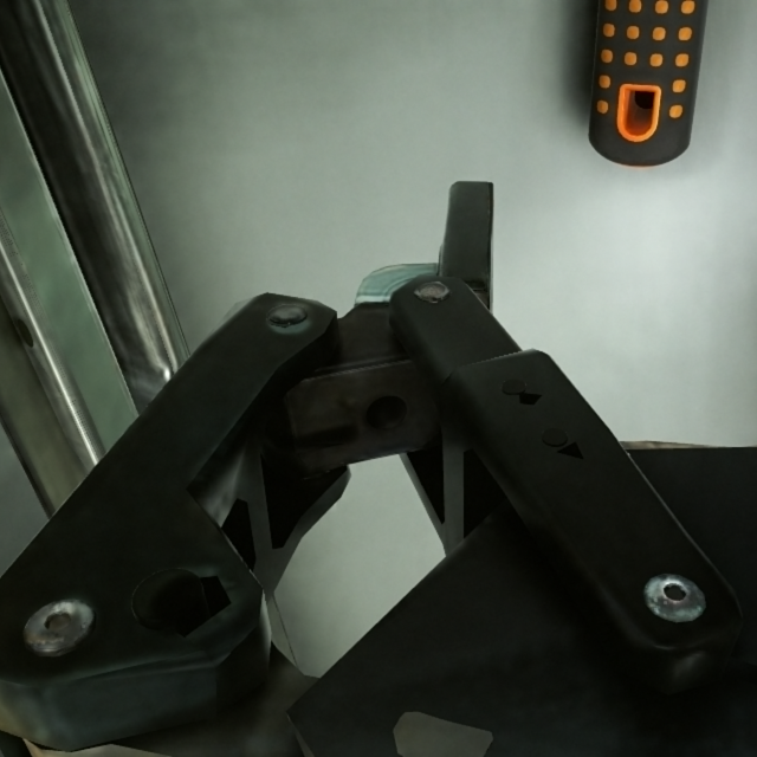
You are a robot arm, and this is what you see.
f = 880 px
Let me know if the spot at pixel [655, 47] or the spot at pixel [730, 311] is nearer to the fingertips.
=> The spot at pixel [655, 47] is nearer.
How far ahead along the tool axis is the black screwdriver from the TCP (millimetres)?
=> Still 80 millimeters.
Does the end effector need a leftward or rightward shift to align with the black screwdriver?
=> Pretty sure it's right.
